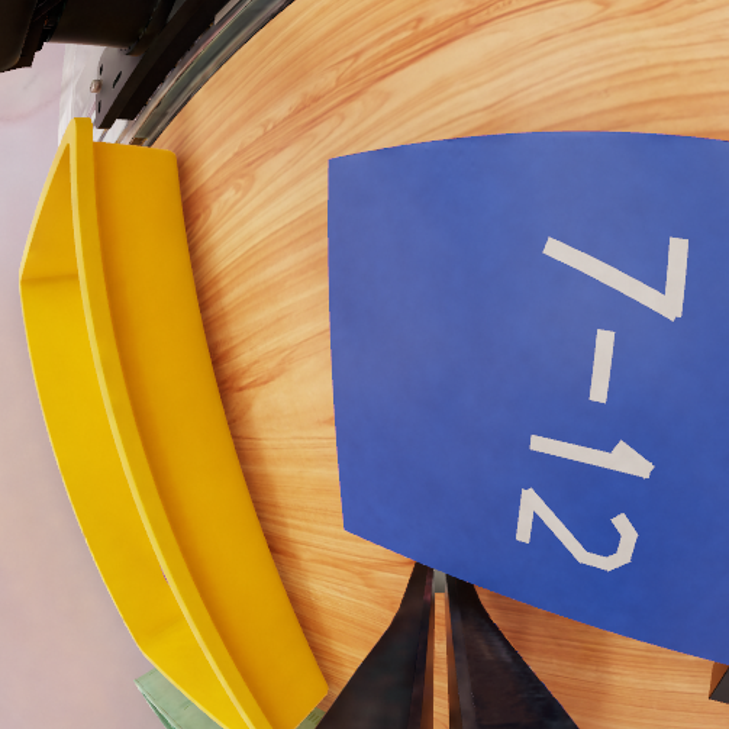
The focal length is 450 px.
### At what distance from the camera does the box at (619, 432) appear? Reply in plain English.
I'd say 76 millimeters.

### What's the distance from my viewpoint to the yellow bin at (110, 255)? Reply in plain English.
Maybe 193 millimeters.

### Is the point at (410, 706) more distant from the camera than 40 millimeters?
yes

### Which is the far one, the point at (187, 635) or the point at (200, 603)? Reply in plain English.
I think the point at (187, 635).

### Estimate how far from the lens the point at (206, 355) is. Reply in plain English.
Its depth is about 231 millimeters.

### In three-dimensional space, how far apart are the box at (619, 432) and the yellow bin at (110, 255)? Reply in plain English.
I get 218 millimeters.

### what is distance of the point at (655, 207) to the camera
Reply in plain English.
Estimated at 64 millimeters.

